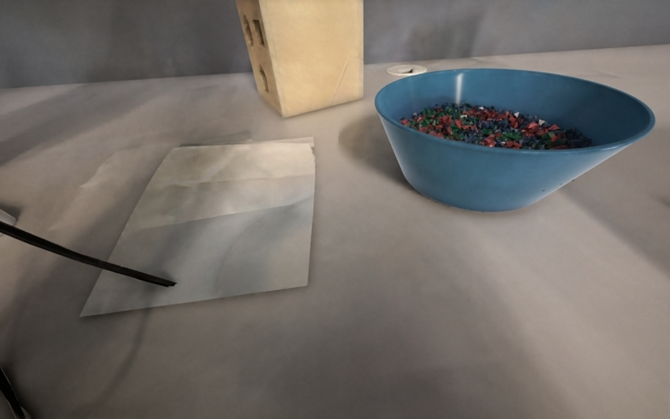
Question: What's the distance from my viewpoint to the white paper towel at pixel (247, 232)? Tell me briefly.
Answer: 19.3 cm.

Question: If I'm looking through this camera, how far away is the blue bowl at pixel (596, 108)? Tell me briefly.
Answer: 19.2 cm or so.

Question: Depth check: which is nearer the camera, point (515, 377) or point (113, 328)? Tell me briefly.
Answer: Closer: point (515, 377)

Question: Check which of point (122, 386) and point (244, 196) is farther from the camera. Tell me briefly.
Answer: I'd go with point (244, 196).

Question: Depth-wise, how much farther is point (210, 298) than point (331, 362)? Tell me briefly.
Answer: 2.9 cm more distance.

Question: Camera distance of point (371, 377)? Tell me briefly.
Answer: 11.7 cm from the camera.

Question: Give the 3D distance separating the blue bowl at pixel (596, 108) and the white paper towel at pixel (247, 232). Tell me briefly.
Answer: Around 28.2 cm, point to point.

